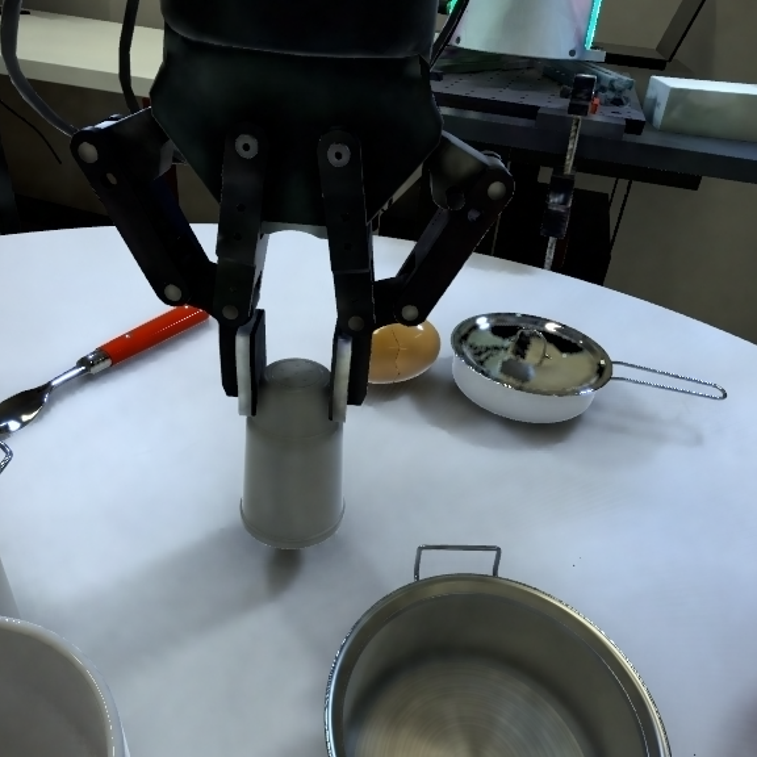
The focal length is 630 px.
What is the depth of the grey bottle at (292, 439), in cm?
25.3
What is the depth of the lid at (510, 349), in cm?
38.0
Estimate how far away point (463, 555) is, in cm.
28.3
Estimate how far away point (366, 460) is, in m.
0.331
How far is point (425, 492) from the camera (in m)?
0.315
